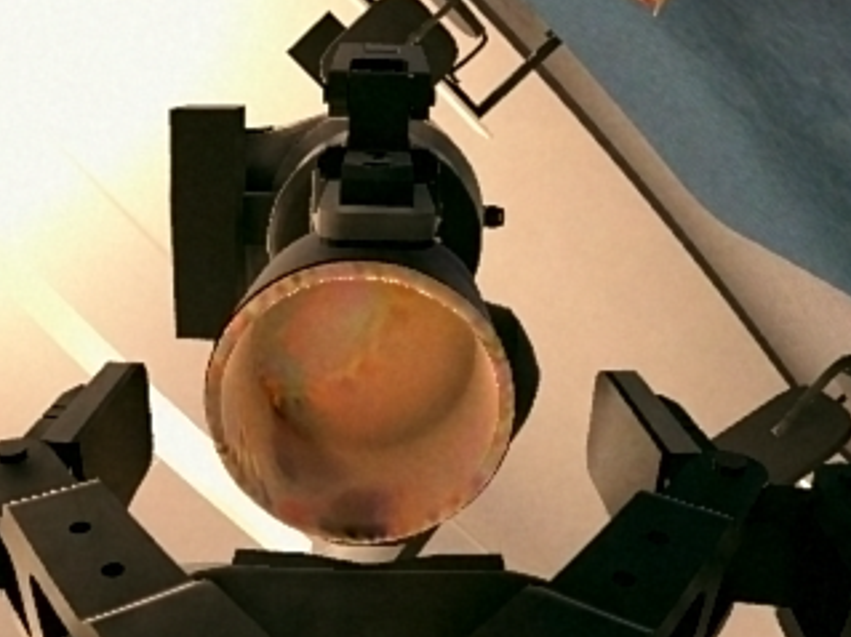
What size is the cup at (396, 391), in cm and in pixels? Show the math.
Actual size: about 5.7 cm
Edges: (205, 379), (517, 400)
Size in the image = sqrt((517 - 205)^2 + (400 - 379)^2) = 313 px
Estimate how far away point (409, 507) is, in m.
0.152
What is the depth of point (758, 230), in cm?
64.3
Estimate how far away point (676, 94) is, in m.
0.561
